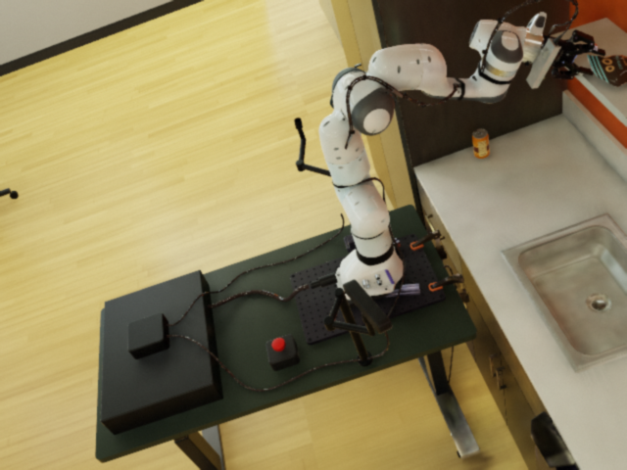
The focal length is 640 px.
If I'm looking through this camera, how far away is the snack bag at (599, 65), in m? 1.70
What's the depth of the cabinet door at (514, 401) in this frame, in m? 2.13
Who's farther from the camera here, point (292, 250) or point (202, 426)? point (292, 250)
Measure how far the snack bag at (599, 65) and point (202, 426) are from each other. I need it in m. 1.51
